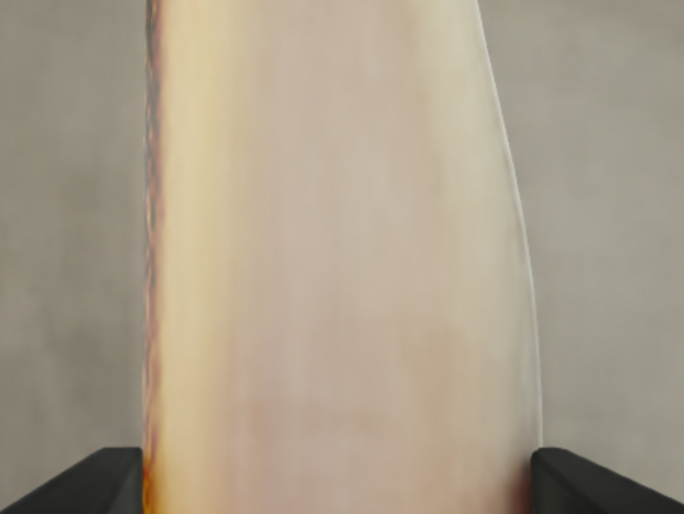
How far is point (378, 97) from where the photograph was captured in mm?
75

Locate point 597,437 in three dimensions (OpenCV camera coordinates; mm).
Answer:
(41, 29, 196)

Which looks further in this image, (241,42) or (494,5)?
(494,5)

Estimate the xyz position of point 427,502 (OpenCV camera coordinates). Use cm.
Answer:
(0.5, 1.5, 7.3)

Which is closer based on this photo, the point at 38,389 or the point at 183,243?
the point at 183,243

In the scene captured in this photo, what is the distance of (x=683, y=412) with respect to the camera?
0.196 metres

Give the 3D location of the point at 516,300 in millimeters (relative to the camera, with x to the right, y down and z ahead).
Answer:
(11, 3, 76)

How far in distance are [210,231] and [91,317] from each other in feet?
0.409

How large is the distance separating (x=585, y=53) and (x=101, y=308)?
0.290 ft

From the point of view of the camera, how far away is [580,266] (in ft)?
0.644

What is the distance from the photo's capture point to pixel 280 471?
0.072 meters

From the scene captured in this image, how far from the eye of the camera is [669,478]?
0.196m

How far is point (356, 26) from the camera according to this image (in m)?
0.075

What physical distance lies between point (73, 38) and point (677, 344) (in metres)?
0.110

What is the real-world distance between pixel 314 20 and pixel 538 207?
0.415 feet

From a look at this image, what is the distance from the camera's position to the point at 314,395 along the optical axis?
0.073 metres

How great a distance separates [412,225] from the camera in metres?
0.074

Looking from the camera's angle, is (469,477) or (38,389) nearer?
(469,477)

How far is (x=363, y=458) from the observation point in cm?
7.2
